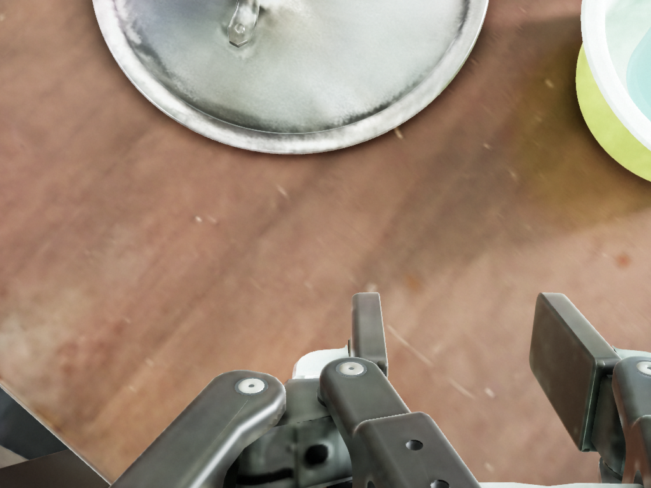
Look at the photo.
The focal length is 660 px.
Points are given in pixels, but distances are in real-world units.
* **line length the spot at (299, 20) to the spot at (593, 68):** 5.2 inches
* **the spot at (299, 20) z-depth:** 12.1 inches
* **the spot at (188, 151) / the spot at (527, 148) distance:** 6.2 inches
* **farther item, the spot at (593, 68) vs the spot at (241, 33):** the spot at (241, 33)
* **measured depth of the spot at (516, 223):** 11.9 inches
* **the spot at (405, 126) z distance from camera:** 12.2 inches
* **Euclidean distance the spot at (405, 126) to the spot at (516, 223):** 2.7 inches
